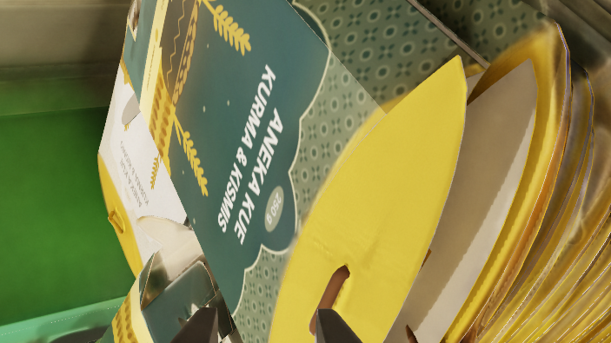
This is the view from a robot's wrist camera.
Input: What distance lies between the point at 370,24 and the tips of the gripper? A rough figure will do.
Output: 0.09 meters
Input: Please tell me how far I should go up or down in the gripper frame to center on the point at 144,337. A rough figure will do.
Output: down 0.15 meters
Input: How much further along its pointing direction must the tool tip go to reach the level of the point at 144,337? A rough figure will do.
Output: 0.18 meters
Input: Relative to where the hand is now, is the point at 144,337 left or right?
Output: left
Input: How far off is the point at 138,200 from the hand's fingertips? A rough figure will do.
Output: 0.43 meters
